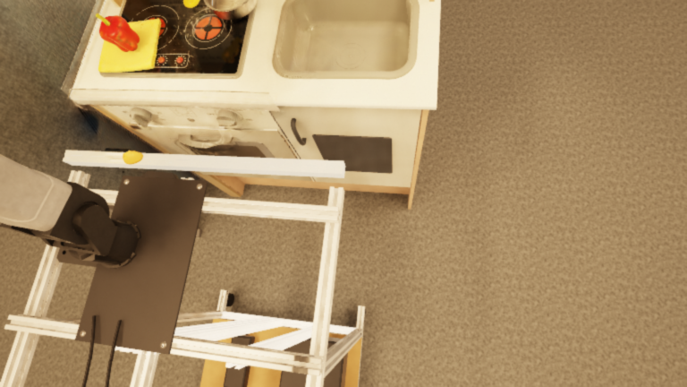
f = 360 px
[request] What is the direct line distance between the red bell pepper @ (x=121, y=31) and the surface at (x=49, y=9) in millimetres? Tell me briefly.
[reply] Just about 304 mm.
[request] At what distance from the camera does the red bell pepper @ (x=121, y=31) appear in millimetres? Tell me briefly.
[reply] Approximately 610 mm.
[request] For this image, determine the depth of the surface at (x=377, y=143). Answer in millimetres. Tell me briefly.
[reply] I'd estimate 719 mm.
